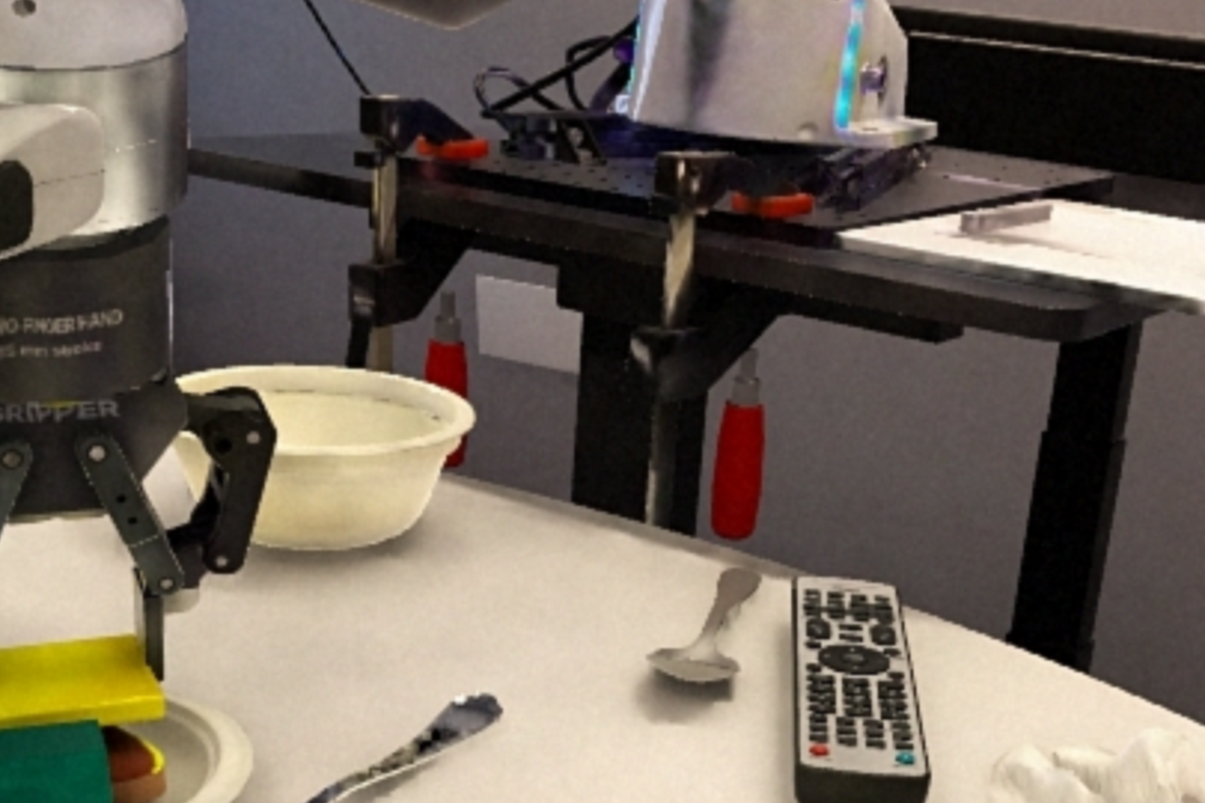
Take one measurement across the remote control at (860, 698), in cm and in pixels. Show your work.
Real size ≈ 5.0 cm
Edges: (791, 698), (915, 698)
Size in pixels = 915 − 791 = 124 px
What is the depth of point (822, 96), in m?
1.03
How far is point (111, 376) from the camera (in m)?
0.53
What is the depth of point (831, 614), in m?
0.77
